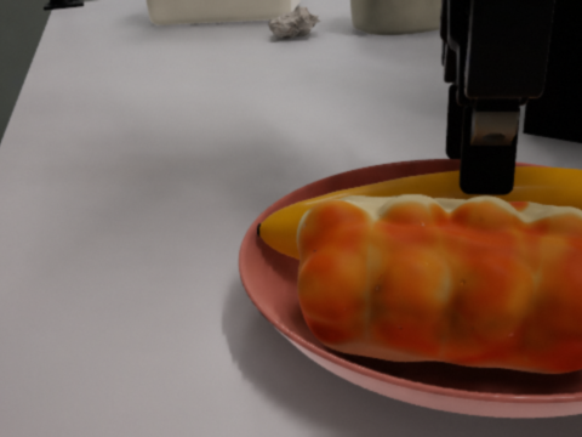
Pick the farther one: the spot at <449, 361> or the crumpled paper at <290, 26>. crumpled paper at <290, 26>
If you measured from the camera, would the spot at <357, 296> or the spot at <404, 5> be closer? spot at <357, 296>
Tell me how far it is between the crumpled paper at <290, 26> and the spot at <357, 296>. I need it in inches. 26.6
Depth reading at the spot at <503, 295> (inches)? 8.5
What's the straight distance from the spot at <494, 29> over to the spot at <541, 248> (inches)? 3.1
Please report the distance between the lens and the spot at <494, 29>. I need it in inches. 9.5
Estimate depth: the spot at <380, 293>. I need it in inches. 9.0
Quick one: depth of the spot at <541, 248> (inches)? 8.8
